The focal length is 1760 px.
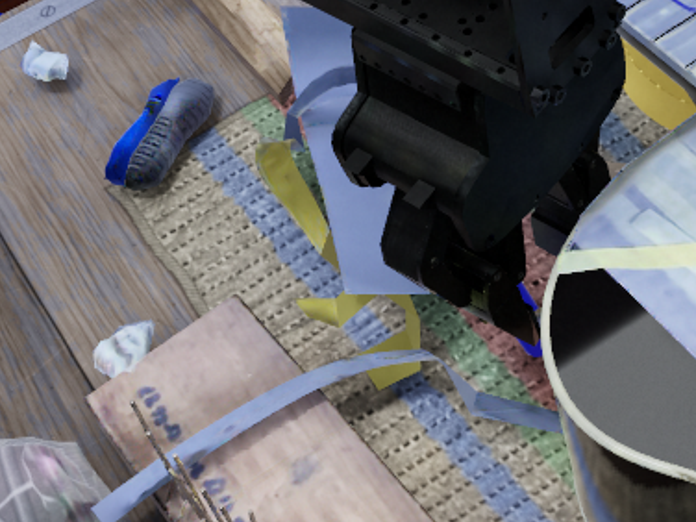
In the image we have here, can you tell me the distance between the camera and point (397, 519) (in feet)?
2.024

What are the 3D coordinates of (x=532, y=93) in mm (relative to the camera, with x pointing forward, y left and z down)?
(489, -51, -47)

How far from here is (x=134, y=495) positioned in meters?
0.642

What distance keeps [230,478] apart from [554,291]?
0.485ft

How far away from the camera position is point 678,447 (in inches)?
20.71

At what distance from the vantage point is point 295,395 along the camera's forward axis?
0.649 meters

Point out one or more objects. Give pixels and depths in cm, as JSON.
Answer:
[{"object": "wooden fret wire holder board", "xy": [271, 515], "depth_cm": 63.0}, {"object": "folded olive-yellow strip", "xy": [337, 311], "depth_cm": 65.3}]

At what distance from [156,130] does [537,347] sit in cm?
20.4

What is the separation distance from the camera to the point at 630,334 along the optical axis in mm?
554

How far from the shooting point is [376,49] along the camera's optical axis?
0.528 metres

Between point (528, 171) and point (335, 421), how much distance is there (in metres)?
0.145

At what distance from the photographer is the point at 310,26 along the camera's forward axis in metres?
0.801

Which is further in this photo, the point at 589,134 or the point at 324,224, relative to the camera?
the point at 324,224

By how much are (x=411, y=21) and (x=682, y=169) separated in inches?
5.01

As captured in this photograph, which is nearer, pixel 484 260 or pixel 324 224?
pixel 484 260

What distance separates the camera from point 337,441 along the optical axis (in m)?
0.642

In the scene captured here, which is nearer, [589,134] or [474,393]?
[589,134]

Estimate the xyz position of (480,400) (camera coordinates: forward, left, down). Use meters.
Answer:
(0.665, -0.050, 0.053)
